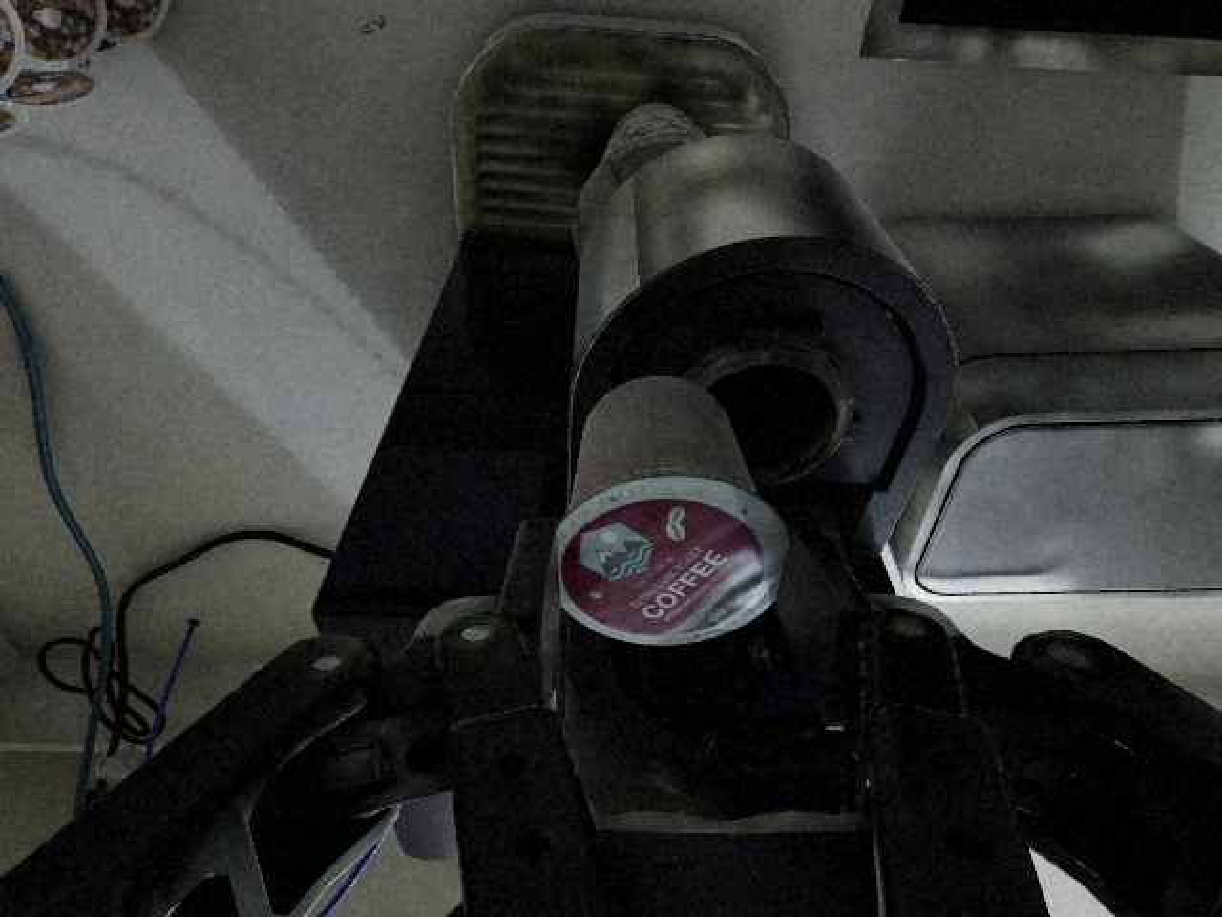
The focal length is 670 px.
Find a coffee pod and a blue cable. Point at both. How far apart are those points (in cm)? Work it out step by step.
Coffee pod: pixel (697, 560), depth: about 13.2 cm
Blue cable: pixel (16, 318), depth: about 50.6 cm
Offset in the image plane: about 48.2 cm
Depth offset = 50.6 - 13.2 = 37.4 cm
Distance = sqrt(offset in the image plane^2 + depth offset^2) = sqrt(48.2^2 + 37.4^2) = 61.0 cm
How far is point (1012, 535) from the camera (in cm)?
35.3
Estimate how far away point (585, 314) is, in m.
0.21
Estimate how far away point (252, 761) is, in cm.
7.1
